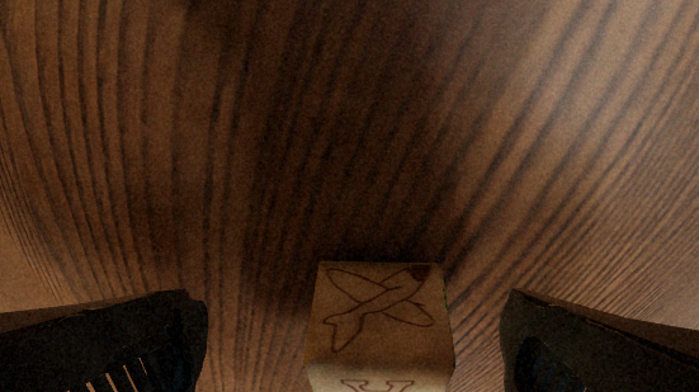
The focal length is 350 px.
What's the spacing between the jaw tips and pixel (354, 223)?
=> 2.2 cm
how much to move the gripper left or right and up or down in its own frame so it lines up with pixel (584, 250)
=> right 6.3 cm / up 1.0 cm
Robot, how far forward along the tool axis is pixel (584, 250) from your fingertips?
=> 1.2 cm
